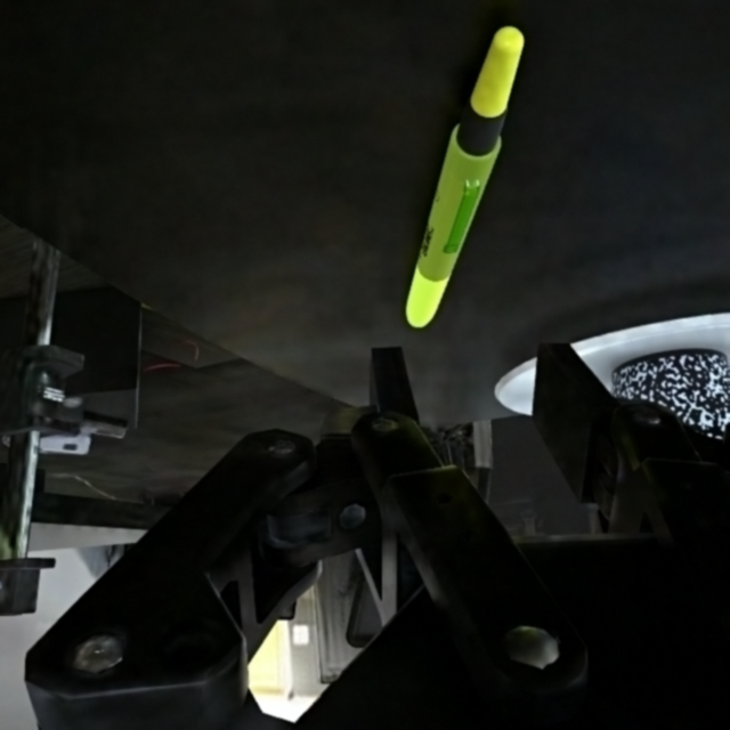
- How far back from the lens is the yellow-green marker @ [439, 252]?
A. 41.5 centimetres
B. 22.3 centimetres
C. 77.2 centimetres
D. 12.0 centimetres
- B.
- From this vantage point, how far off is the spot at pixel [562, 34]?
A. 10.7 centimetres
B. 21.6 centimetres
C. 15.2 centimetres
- C.
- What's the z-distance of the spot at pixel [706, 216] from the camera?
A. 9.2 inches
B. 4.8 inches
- A.
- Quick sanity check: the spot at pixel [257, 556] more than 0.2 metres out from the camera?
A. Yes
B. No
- B.
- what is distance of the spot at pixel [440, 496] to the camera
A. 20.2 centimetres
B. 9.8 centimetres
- B.
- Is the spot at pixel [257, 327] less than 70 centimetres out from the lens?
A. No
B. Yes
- B.
